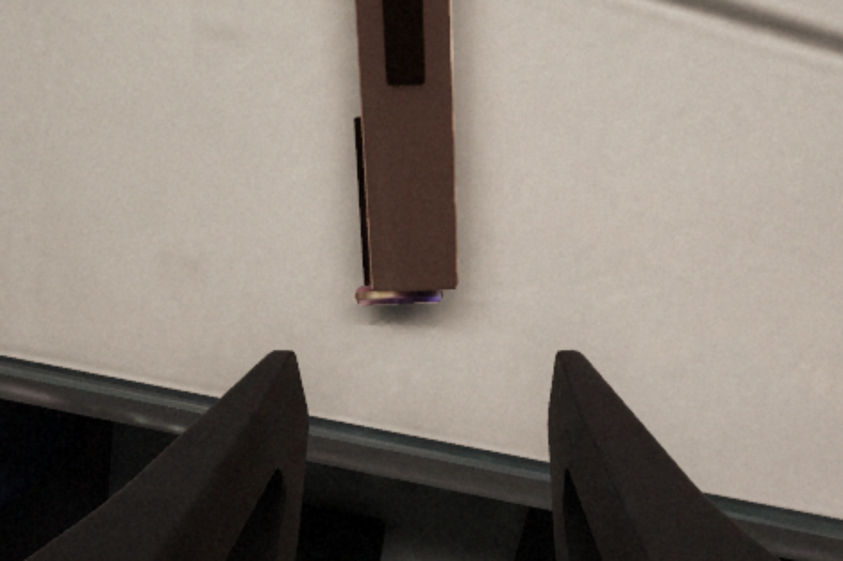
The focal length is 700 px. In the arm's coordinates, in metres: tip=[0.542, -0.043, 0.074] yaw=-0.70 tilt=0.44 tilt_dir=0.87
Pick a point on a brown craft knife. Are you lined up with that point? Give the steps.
Brown craft knife: at (415, 29)
Going straight down, the gripper lands at: (434, 318)
Offset right in the picture ≈ -0.002 m
Offset up in the picture ≈ 0.046 m
Picture right, in the arm's axes = (cos(yaw), sin(yaw)) = (cos(-0.70), sin(-0.70)) = (0.765, -0.644)
Picture up, in the arm's axes = (-sin(yaw), cos(yaw)) = (0.644, 0.765)
Move = offset right × picture right + offset up × picture up = -0.002 × (0.765, -0.644) + 0.046 × (0.644, 0.765) = (0.028, 0.036) m
Target = tip + move = (0.542, -0.043) + (0.028, 0.036) = (0.570, -0.007) m
Distance to move = √(0.028² + 0.036²) = 0.046 m
Lined up (within 0.02 m)? 0.046 ≥ 0.02, so no
